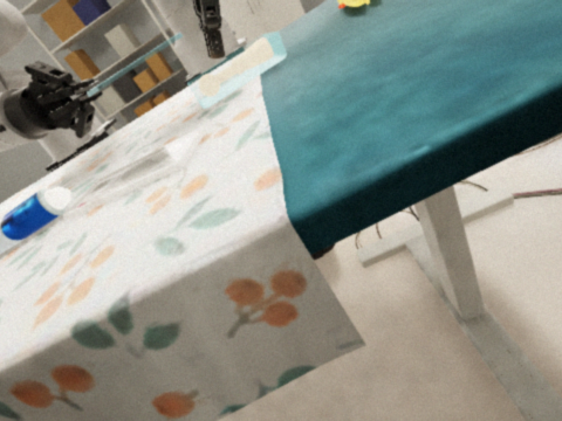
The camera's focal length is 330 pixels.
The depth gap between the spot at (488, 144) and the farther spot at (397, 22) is 175 mm.
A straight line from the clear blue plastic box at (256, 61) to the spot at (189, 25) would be 428 mm long.
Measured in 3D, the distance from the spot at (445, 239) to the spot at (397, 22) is 399 mm.
